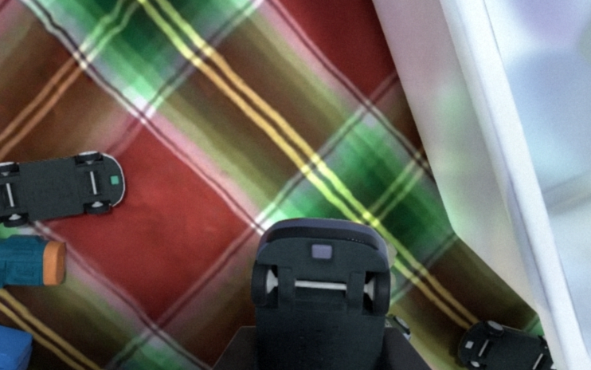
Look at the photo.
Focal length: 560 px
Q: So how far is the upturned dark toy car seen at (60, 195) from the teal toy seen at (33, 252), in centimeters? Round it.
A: They're about 3 centimetres apart.
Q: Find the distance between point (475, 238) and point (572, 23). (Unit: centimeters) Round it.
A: Looks like 12 centimetres.
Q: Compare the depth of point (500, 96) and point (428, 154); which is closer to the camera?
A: The closer one is point (500, 96).
